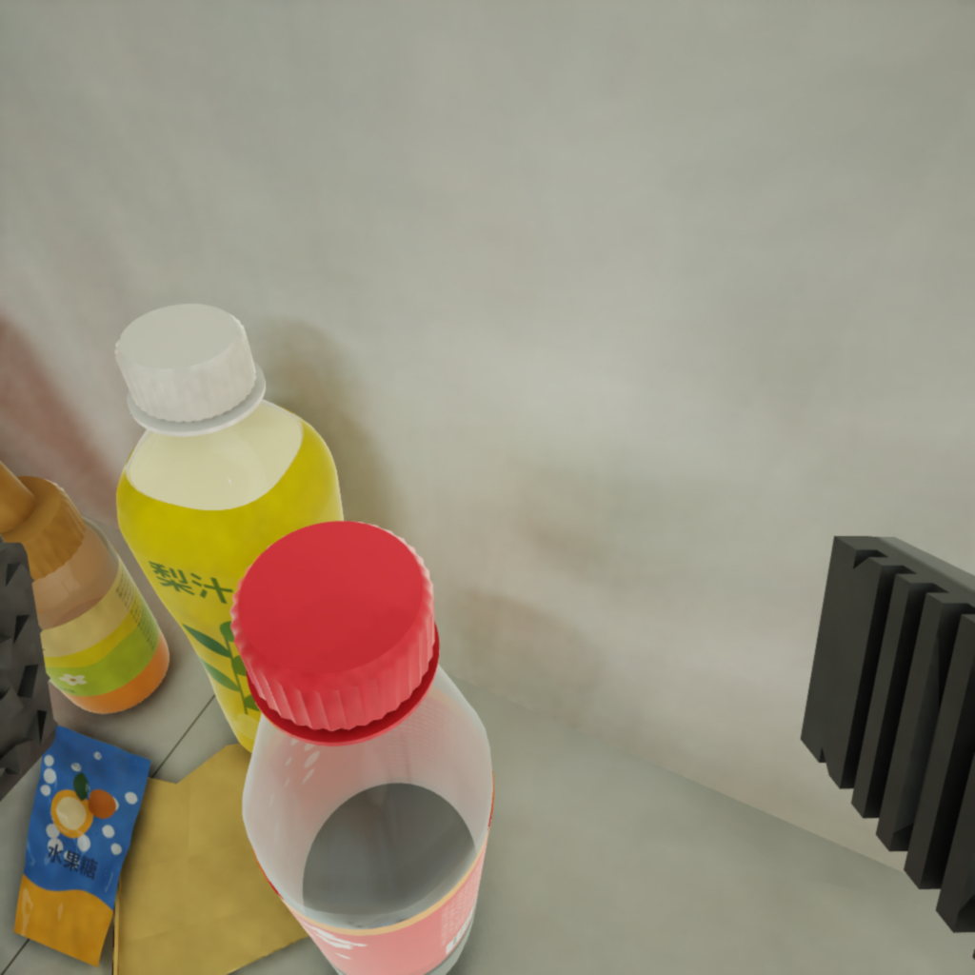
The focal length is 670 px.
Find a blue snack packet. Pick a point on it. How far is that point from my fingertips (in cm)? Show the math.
Where the fingertips would meet: at (448, 642), depth ≈ 7.0 cm
Blue snack packet: at (81, 903), depth ≈ 25.6 cm
Ahead = object depth - fingertip depth = 25.6 - 7.0 = 18.6 cm
Right of the fingertips ≈ -15.0 cm
Down from the fingertips ≈ 14.2 cm
Distance = √(ahead² + right² + down²) = √(18.6² + (-15.0)² + 14.2²) = 27.8 cm
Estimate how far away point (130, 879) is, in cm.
26.9
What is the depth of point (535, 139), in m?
0.14
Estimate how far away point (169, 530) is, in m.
0.18
